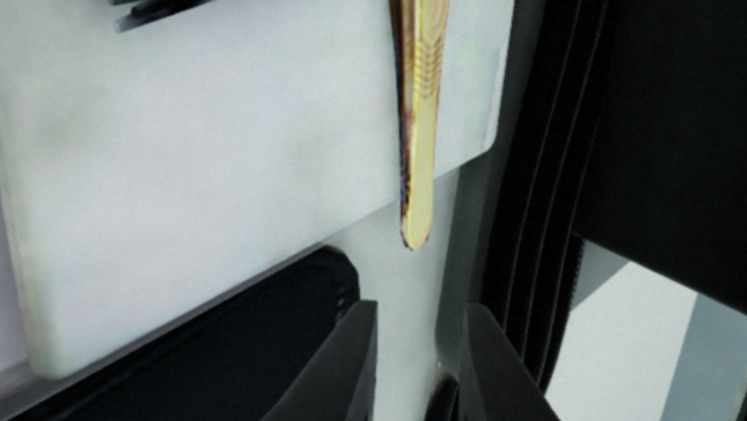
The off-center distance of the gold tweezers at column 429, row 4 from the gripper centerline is 0.001 m right.
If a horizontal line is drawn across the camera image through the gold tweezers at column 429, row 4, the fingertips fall below it.
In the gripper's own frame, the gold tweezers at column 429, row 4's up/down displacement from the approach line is 0.048 m up.
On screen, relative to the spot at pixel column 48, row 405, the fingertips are higher.
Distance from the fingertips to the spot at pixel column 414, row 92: 0.036 m.
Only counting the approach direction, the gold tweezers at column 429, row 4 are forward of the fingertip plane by 0.009 m.
